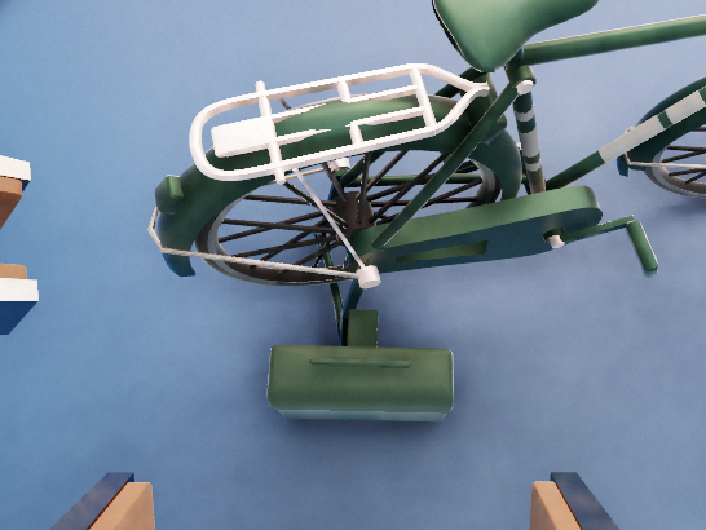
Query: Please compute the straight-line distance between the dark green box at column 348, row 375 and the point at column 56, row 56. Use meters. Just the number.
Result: 0.150
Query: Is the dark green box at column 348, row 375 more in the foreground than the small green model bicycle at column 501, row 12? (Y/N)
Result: N
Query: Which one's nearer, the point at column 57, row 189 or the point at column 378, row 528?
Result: point at column 378, row 528
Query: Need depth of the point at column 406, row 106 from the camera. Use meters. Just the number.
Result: 0.098
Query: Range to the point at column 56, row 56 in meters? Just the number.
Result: 0.202
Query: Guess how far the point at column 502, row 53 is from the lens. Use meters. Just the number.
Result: 0.079
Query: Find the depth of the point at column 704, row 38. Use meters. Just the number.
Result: 0.198
